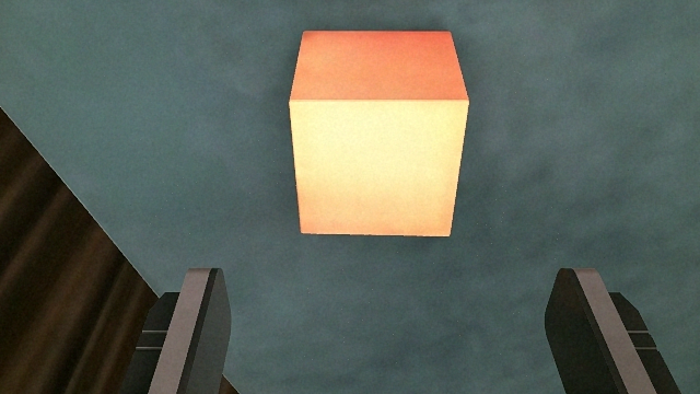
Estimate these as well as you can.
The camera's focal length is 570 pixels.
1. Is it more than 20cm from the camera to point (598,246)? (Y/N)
Y
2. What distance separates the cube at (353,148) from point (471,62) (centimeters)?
roughly 7cm
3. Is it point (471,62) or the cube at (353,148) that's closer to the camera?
the cube at (353,148)
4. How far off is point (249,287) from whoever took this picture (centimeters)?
roughly 28cm
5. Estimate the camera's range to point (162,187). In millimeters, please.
roughly 240mm
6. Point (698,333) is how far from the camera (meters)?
roughly 0.30m
